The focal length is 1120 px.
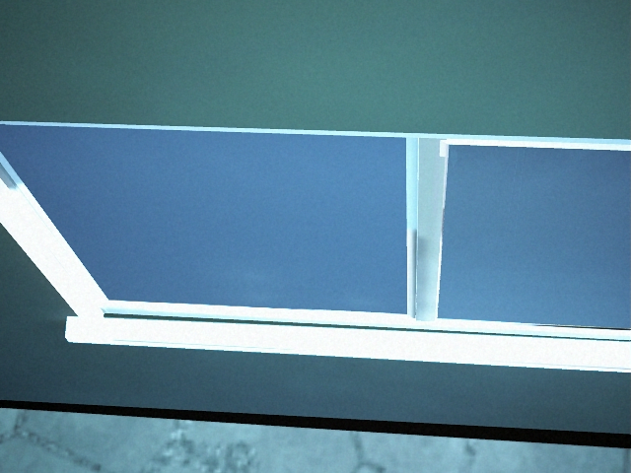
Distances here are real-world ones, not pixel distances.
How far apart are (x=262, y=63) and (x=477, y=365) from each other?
1412 mm

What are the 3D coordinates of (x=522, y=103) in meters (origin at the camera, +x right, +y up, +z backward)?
(0.291, 0.187, -1.577)

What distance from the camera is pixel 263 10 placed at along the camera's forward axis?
4.632ft

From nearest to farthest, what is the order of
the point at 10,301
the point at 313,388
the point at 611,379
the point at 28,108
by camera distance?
1. the point at 28,108
2. the point at 10,301
3. the point at 611,379
4. the point at 313,388

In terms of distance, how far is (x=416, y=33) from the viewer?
1433 millimetres

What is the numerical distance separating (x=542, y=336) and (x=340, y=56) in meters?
1.212

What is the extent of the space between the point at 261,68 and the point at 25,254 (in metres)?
0.933

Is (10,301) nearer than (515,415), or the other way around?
(10,301)

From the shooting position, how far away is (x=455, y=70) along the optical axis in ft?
4.951

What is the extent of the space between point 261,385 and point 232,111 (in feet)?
5.007

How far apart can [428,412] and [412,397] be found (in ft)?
0.521

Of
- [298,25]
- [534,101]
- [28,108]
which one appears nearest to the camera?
[298,25]

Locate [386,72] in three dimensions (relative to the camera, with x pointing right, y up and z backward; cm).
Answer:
(9.7, 22.4, -152.6)

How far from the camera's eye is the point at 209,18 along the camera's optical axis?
56.57 inches

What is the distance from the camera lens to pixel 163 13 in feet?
4.706

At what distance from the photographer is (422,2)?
1.371m

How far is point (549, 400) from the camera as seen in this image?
298.9 centimetres

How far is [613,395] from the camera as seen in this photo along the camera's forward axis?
290.1 centimetres

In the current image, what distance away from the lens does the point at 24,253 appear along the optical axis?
2.266 metres

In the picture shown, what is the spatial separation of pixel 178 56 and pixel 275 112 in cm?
18.9

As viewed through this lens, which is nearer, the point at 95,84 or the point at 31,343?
the point at 95,84

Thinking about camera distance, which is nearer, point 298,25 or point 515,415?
point 298,25

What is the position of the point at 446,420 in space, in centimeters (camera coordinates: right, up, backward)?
(38.1, -53.6, -326.7)
